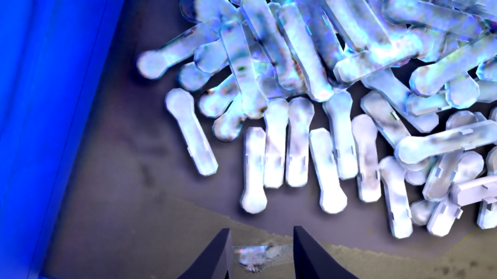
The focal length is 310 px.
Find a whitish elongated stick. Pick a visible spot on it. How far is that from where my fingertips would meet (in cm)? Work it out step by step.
Where the fingertips would meet: pixel (262, 240), depth ≈ 11.4 cm
Whitish elongated stick: pixel (255, 178), depth ≈ 13.6 cm
Forward = object depth - fingertip depth = 13.6 - 11.4 = 2.2 cm
Right of the fingertips ≈ -0.2 cm
Down from the fingertips ≈ -2.0 cm
Straight-line distance = √(forward² + right² + down²) = √(2.2² + (-0.2)² + (-2.0)²) = 3.0 cm
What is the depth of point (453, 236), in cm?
14.4
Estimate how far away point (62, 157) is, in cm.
12.4
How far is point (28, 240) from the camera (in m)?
0.125
